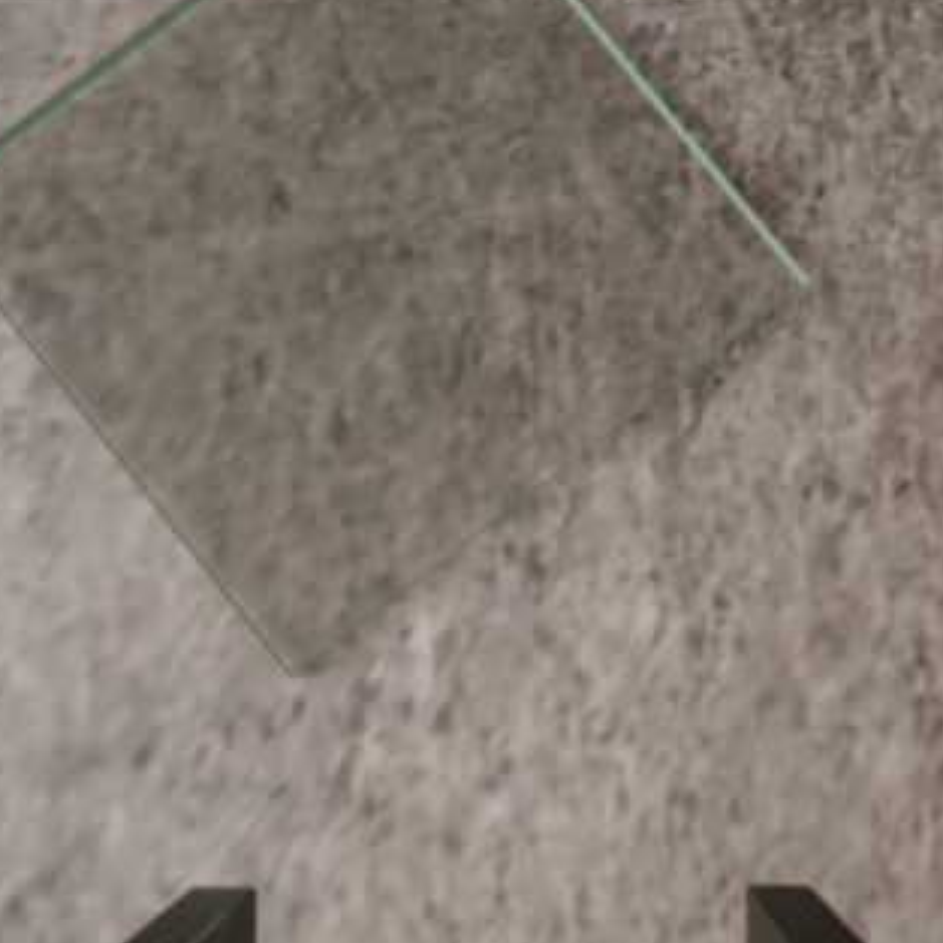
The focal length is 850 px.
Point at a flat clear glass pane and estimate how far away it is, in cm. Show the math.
Pixel: (420, 257)
Edges: (100, 439), (617, 46)
Apparent size = √((617 − 100)² + (439 − 46)²) = 649 px
True size ≈ 15.8 cm
Distance from the camera = focal length × true size ÷ apparent size = 850 × 15.8 ÷ 649 = 20.7 cm
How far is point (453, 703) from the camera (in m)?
0.210
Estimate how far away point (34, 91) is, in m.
0.210
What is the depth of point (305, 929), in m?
0.209
